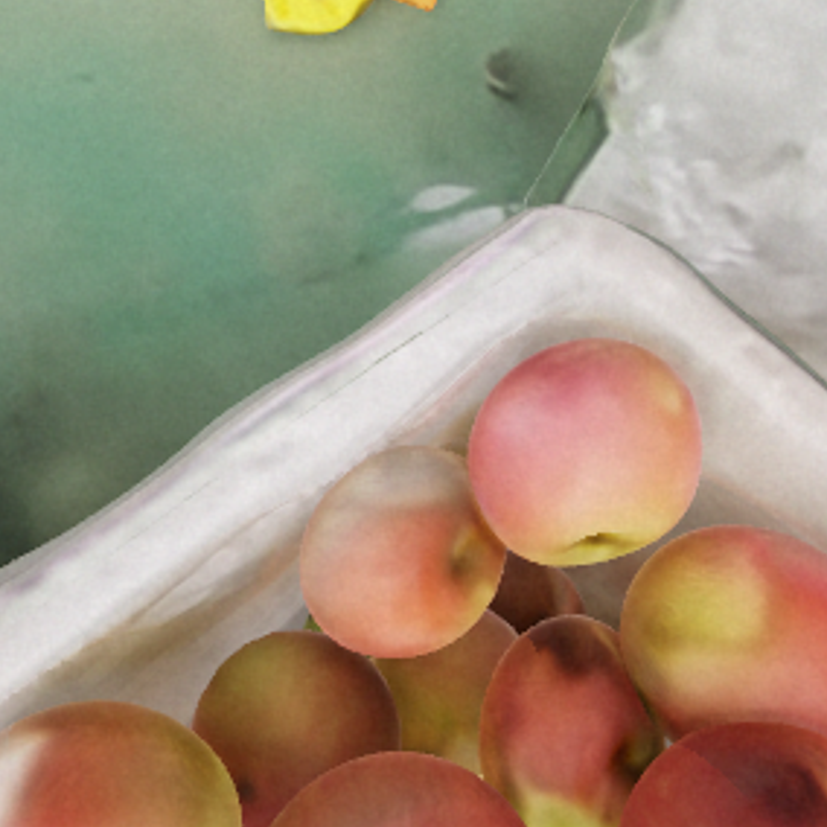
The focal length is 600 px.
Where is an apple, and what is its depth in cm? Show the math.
Location: (752, 592)
Edge pixels: (754, 721), (769, 530)
Span in pixels = sqrt((769 - 754)^2 + (721 - 530)^2) = 192 px
Actual span: about 5.6 cm
Depth = focal length * actual span / span in pixels = 600 * 5.6 / 192 = 17.5 cm
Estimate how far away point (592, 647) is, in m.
0.187
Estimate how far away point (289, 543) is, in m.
0.229
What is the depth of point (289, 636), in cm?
21.8
